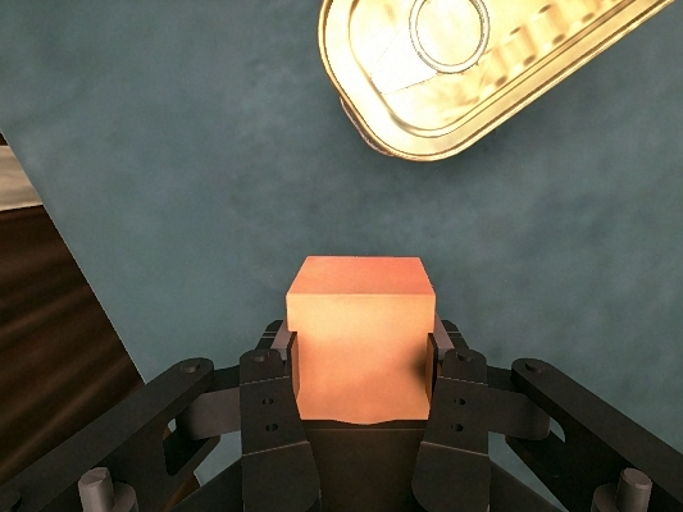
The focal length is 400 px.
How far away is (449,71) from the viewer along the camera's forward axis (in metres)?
0.098

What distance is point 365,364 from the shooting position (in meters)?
0.139

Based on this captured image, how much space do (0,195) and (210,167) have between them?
7.71 inches

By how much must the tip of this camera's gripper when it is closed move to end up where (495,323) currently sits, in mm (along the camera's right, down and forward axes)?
(73, 4, 49)

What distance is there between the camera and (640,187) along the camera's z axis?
0.185m

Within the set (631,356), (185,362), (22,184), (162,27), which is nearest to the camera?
(185,362)

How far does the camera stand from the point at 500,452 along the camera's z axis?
227 mm

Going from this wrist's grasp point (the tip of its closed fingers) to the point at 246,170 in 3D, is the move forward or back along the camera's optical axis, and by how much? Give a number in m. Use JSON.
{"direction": "forward", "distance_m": 0.035}

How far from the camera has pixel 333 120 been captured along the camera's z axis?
7.29 inches

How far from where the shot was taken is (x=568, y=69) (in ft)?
0.315

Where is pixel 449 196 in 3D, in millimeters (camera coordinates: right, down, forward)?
(53, -29, 191)

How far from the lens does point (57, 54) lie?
0.185m

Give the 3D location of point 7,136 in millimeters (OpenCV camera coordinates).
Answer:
(-158, -57, 196)

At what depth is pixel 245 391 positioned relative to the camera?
0.305 feet

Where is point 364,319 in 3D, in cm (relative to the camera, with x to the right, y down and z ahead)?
(0.8, 2.2, 13.5)

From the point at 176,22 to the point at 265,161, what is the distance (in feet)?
0.230

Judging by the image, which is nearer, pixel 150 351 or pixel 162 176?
pixel 162 176

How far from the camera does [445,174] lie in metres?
0.189

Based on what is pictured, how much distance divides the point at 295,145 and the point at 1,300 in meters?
0.225

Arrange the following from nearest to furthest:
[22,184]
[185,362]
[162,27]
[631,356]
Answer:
[185,362]
[162,27]
[631,356]
[22,184]

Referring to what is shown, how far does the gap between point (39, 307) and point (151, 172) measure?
17.1 centimetres

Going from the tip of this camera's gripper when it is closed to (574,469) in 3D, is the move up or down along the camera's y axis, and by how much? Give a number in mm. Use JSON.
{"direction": "down", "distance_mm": 18}

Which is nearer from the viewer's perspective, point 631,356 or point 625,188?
point 625,188

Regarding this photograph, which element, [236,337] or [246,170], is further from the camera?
[236,337]

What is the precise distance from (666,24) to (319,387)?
0.213 metres

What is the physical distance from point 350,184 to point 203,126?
7.4 centimetres

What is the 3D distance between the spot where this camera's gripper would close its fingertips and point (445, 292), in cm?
6.6
